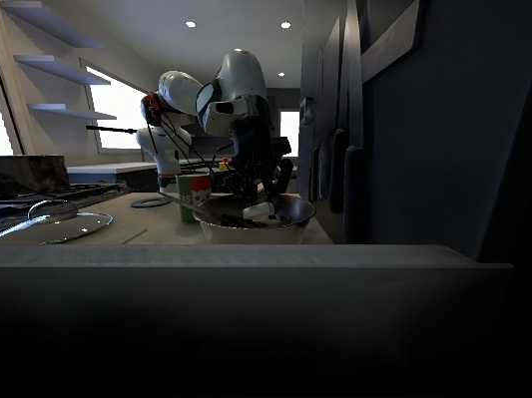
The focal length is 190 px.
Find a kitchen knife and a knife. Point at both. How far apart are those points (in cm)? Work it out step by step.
Kitchen knife: pixel (334, 193), depth ≈ 30.0 cm
Knife: pixel (352, 206), depth ≈ 23.3 cm
Gap across the image ≈ 2.0 cm
Depth gap = 30.0 - 23.3 = 6.7 cm
Distance = sqrt(gap across the image^2 + depth gap^2) = sqrt(2.0^2 + 6.7^2) = 7.0 cm
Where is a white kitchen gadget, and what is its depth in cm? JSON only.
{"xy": [255, 210], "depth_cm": 27.0}
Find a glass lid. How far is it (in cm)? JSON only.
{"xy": [41, 225], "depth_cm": 35.2}
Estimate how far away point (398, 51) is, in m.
0.163
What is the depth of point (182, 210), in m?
0.431
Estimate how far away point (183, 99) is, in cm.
54.9
